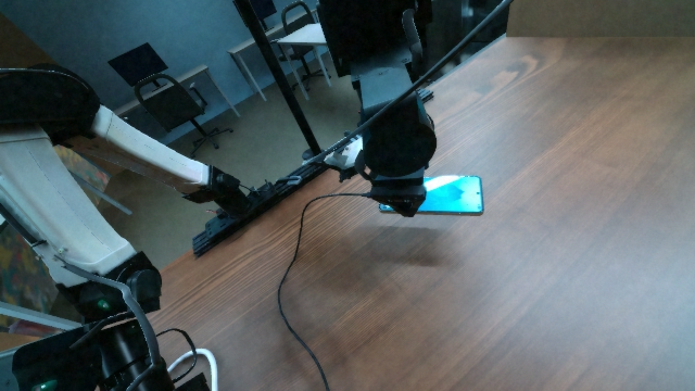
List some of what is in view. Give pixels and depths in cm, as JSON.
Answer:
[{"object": "white power cord", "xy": [214, 371], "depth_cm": 37.0}]

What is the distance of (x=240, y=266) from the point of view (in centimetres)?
52.4

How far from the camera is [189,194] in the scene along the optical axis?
1.615 ft

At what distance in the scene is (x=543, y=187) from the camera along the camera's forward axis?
1.356ft

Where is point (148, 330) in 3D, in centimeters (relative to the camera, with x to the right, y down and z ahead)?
(-15.7, 10.6, 18.7)

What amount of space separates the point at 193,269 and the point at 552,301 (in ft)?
2.243

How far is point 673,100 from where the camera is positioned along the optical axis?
1.456 ft

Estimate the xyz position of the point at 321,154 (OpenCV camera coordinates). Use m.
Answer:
(-0.023, -0.037, 0.213)

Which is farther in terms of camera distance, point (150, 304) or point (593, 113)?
point (593, 113)

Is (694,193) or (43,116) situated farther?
(694,193)

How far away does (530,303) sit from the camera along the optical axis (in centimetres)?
31.0

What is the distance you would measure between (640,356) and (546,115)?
461 mm

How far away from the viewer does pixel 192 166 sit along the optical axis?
18.35 inches

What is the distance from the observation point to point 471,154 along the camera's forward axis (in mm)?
520

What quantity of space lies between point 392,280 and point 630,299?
28.4cm

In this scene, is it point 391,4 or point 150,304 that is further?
point 150,304

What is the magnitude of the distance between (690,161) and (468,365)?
0.462 m

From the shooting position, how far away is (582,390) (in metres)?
0.247
